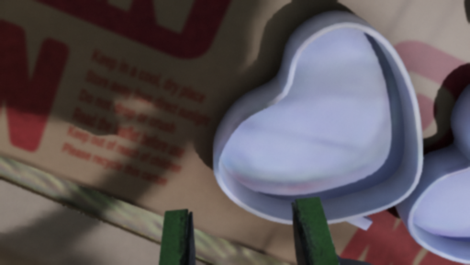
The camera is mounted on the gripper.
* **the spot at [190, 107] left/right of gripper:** left
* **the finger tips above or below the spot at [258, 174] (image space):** below
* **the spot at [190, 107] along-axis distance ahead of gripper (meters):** 0.06
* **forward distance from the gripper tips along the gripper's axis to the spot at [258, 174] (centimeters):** 6
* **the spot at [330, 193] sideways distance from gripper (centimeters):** right: 4
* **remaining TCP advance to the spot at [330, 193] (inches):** 2
